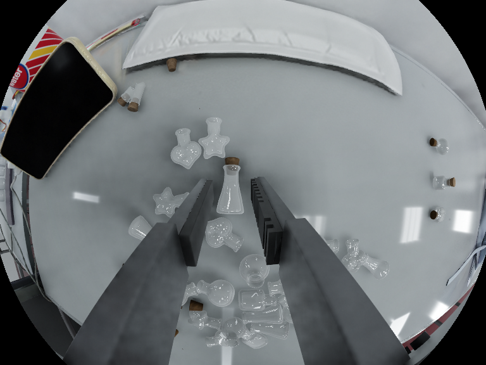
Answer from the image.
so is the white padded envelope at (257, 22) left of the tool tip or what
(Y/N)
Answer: N
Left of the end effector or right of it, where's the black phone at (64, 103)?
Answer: left
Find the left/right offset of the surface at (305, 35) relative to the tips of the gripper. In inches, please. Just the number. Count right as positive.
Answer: 2
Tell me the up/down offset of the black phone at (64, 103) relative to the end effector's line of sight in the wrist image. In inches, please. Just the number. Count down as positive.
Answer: -3
